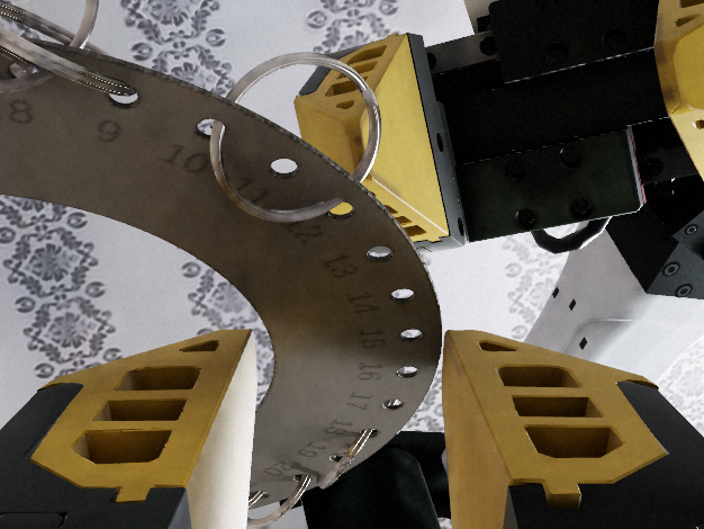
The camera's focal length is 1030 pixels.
- Determine the distance from the grey ring seen at 160,162 to the spot at 16,513.
A: 1.0 cm B: 1.7 cm C: 2.9 cm D: 4.8 cm
- D
- Is the camera closer to the spot at 16,513 than to the spot at 368,104?
A: No B: Yes
- B
- How do the grey ring seen at 160,162 and the spot at 432,101 compare, which is closer to the camera?
A: the grey ring seen at 160,162 B: the spot at 432,101
- A
